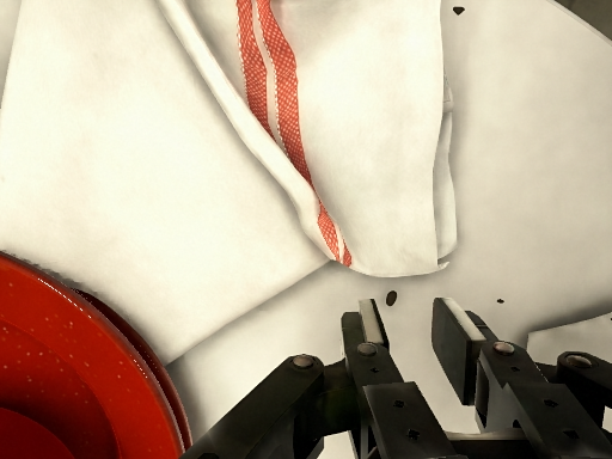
Along the gripper's own axes, pixel (257, 155) is offset from the fingertips by 0.058 metres left, 0.061 metres up and 0.032 metres forward.
The axial distance from the jaws to pixel (488, 22) is 0.061 metres.
With respect to the fingers, pixel (601, 81) is located on the right.
The remaining forward travel before the fingers are even with pixel (601, 81) is 0.062 metres.
Lining my fingers up with pixel (488, 22) takes a sideways move of 0.045 metres right.
